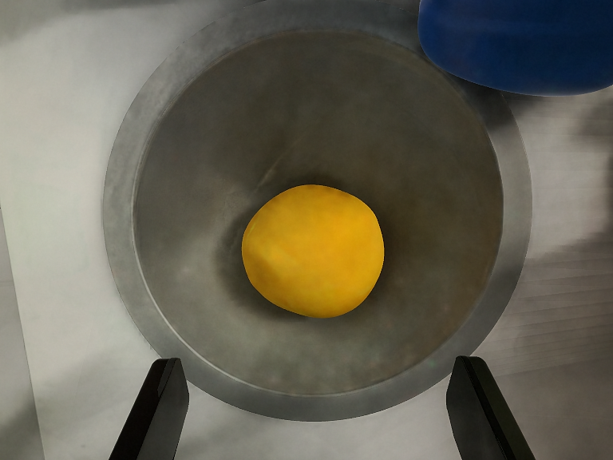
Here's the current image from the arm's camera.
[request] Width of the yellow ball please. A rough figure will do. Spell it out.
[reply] Six centimetres.
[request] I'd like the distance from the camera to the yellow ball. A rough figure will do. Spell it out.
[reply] Fourteen centimetres.
